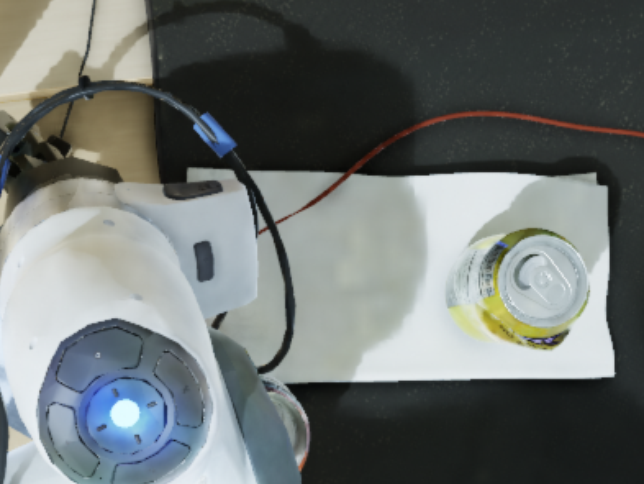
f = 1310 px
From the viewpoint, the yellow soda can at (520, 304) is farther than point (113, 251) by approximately 20.8 centimetres.
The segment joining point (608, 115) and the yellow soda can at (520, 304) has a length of 21.0 centimetres.
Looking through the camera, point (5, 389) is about 67.9 centimetres away.
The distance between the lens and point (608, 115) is 91.0 centimetres.
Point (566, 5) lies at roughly 89.2 centimetres from the camera.
